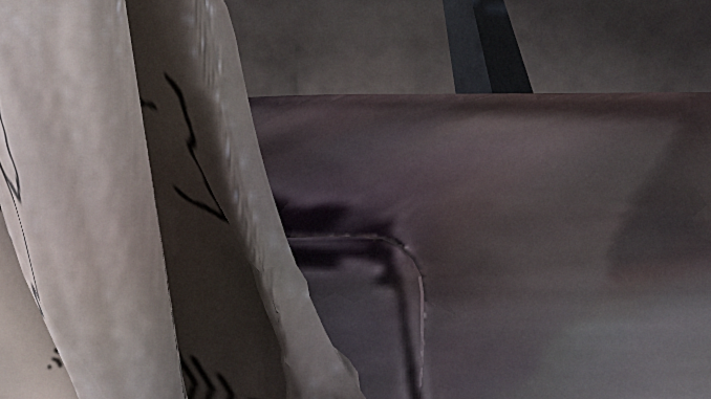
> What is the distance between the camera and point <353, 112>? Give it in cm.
17.1
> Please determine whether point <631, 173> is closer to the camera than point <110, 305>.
No.
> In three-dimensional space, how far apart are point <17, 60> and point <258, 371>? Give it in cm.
5.1
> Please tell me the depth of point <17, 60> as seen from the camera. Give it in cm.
5.9
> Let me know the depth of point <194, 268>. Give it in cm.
9.6
